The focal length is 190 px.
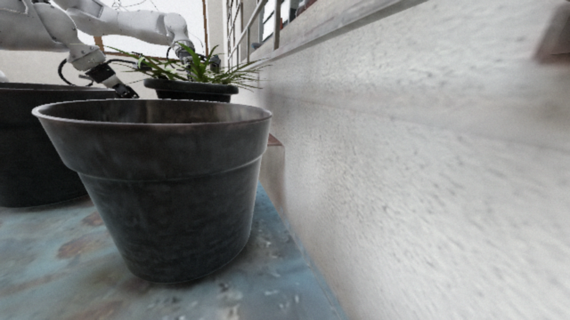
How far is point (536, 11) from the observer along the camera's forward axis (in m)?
0.106

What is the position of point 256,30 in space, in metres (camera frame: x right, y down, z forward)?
(-0.202, -0.904, 1.317)

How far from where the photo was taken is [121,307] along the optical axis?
5.56 inches

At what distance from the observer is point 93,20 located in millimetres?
681

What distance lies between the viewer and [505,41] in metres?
0.118

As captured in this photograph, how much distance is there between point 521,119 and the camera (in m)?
0.113

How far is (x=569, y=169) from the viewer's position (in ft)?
0.324

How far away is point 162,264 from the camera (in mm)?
141

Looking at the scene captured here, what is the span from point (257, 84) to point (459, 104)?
769mm

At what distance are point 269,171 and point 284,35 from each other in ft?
1.394

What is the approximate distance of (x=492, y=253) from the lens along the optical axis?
0.129 m

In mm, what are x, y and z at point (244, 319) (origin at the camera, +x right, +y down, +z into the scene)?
(-30, 118, 139)

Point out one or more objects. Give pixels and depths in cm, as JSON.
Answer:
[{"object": "black round pot", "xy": [206, 167], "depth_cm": 11.5}, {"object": "black rectangular planter", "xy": [160, 86], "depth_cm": 35.9}]

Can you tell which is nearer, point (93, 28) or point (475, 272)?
point (475, 272)

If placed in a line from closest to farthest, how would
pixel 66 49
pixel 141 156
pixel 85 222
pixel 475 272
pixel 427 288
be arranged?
pixel 141 156
pixel 475 272
pixel 427 288
pixel 85 222
pixel 66 49

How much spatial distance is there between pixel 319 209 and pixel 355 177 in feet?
0.413

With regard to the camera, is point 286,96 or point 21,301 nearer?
point 21,301

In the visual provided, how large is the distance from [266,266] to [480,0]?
0.265 metres
